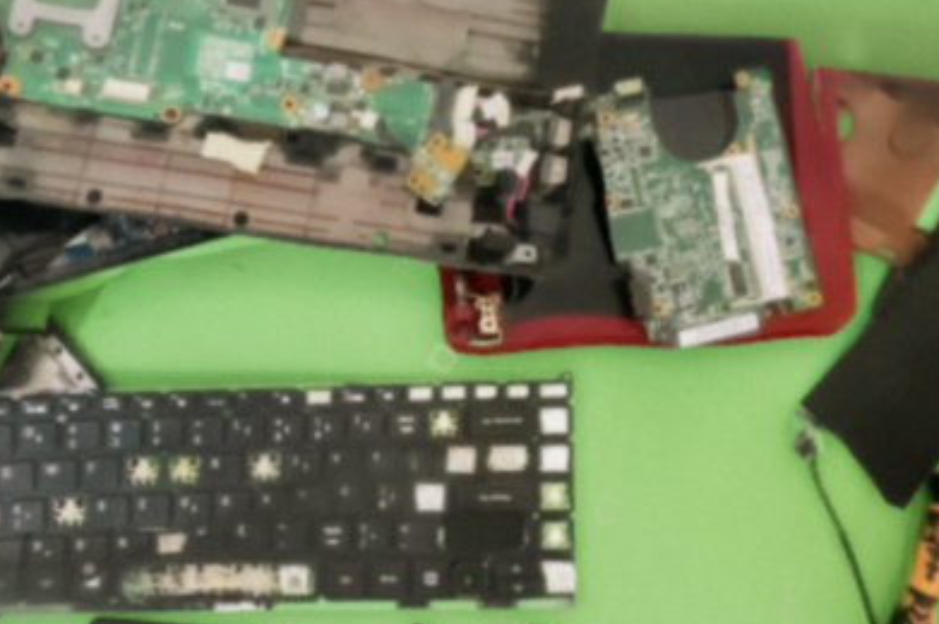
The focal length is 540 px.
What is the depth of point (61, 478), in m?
0.259
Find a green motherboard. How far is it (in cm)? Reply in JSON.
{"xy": [258, 15], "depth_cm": 24.5}
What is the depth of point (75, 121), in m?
0.226
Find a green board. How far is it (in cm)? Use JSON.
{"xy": [704, 262], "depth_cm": 26.5}
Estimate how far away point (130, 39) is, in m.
0.236
